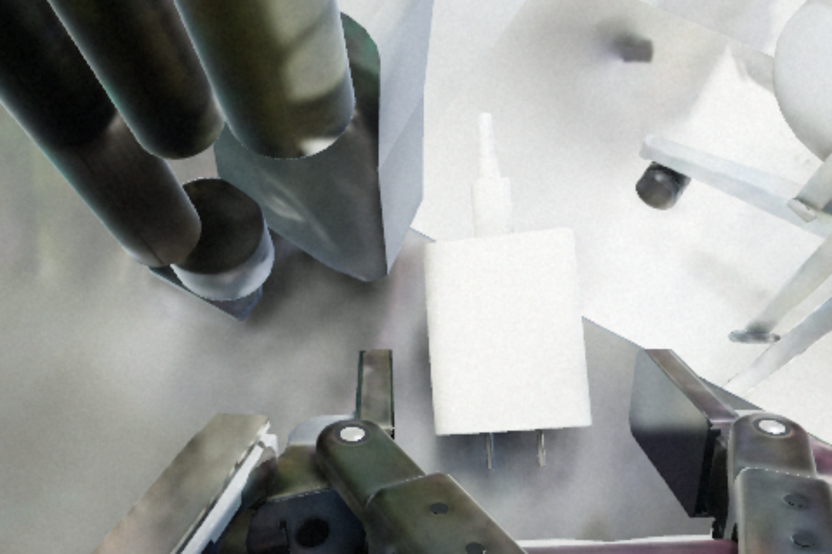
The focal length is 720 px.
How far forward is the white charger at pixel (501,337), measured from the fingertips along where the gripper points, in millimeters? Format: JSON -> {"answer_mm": 6}
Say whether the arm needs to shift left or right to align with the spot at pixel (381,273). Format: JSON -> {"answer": "left"}
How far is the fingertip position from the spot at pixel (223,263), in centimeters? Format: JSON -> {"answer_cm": 7.7}
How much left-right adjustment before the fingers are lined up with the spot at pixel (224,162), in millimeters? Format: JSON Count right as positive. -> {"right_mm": -68}
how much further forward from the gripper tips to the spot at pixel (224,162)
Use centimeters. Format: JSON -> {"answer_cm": 3.0}
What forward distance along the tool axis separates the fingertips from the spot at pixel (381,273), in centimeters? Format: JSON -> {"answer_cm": 1.7}
